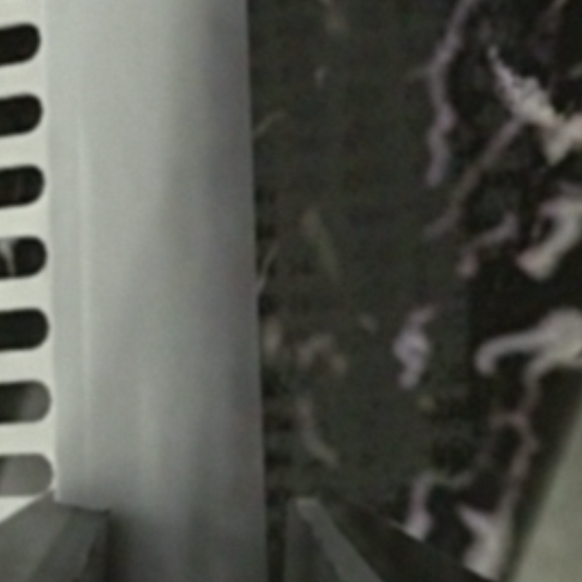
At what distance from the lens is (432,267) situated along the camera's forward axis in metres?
0.276

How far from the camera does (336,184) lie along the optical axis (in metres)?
0.284

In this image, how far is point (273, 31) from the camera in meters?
0.292

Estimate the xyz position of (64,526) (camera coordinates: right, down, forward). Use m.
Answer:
(-0.012, 0.013, 0.082)

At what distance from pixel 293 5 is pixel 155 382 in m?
0.210

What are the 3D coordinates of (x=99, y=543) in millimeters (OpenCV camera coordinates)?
(-10, 13, 82)

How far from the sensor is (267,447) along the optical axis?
28.6 cm

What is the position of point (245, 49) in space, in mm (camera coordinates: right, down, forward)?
(-3, -14, 95)

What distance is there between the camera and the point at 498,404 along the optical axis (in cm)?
26.9

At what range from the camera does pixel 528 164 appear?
10.64 inches

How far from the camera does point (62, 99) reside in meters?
0.093

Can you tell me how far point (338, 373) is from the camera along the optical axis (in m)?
0.281

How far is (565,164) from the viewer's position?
0.879 ft
